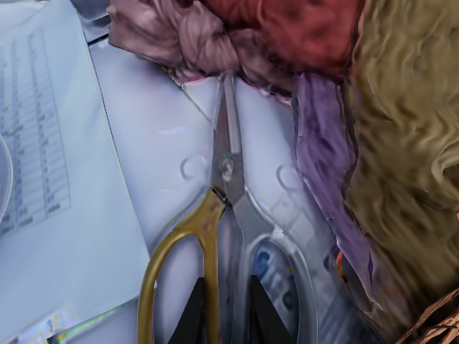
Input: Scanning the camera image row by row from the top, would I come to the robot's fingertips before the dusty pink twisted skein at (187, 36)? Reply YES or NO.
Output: NO.
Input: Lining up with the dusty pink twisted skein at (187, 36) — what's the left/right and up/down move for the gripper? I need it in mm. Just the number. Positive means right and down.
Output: (-29, -142)
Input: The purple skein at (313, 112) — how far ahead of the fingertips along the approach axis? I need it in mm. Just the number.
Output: 63
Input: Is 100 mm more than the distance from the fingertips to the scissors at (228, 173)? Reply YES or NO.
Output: YES.
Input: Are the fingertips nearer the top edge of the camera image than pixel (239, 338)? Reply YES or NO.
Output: YES.
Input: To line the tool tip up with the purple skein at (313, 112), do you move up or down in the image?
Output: up
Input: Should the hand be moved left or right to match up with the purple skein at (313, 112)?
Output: right
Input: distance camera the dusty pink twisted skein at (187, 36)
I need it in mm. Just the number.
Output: 128
